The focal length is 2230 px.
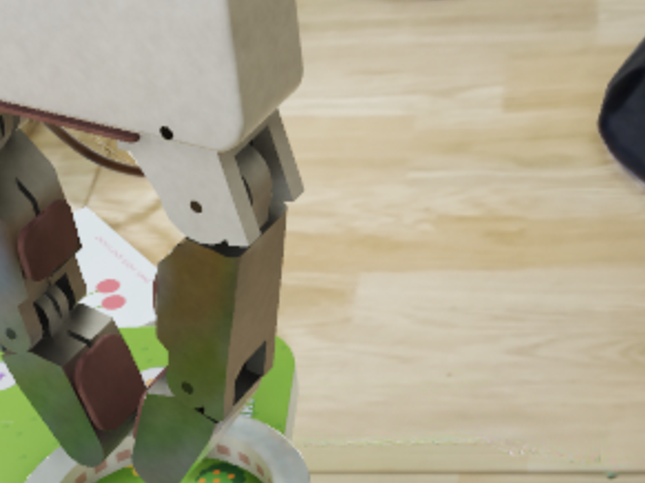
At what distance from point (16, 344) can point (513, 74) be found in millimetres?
940

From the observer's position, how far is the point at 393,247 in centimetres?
152.0

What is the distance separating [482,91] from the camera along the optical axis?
5.520ft

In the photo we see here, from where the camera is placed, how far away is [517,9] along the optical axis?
1785 millimetres

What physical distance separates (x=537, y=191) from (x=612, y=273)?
115 millimetres

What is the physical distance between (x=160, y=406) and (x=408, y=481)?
1.776 feet

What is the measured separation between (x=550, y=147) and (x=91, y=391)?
0.840 m

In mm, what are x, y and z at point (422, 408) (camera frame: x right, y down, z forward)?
(61, 103, 1369)

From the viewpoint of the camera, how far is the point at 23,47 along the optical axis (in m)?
0.721

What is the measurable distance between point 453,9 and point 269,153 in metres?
1.082

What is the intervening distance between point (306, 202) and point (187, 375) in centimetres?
81.2

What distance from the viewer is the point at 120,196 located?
1.611 meters

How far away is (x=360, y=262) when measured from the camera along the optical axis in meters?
1.509

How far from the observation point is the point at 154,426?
2.616ft

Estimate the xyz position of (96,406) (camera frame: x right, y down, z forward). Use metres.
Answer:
(-0.083, 0.061, 0.815)

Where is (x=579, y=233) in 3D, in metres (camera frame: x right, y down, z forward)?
(0.174, -0.005, 1.511)

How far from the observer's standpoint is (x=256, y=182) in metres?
0.724

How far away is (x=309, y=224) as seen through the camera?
1554mm
